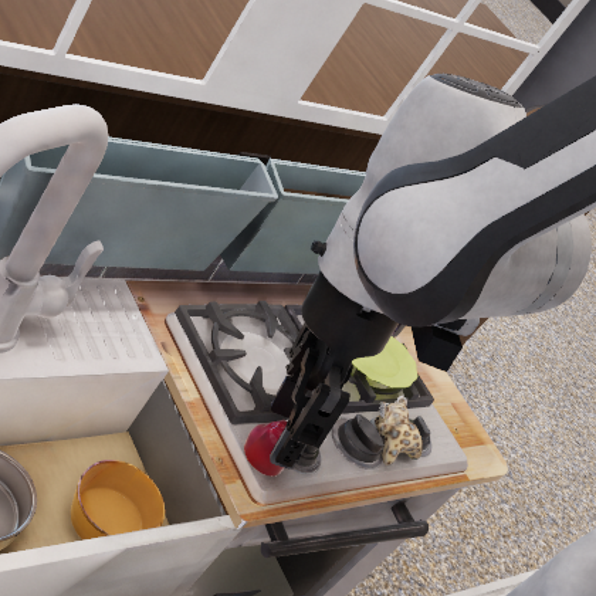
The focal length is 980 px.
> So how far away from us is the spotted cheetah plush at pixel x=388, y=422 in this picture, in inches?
37.7 in.
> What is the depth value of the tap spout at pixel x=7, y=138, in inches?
23.8 in.
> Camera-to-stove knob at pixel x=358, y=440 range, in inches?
36.9 in.
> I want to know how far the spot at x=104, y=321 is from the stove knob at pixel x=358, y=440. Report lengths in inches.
10.4 in.
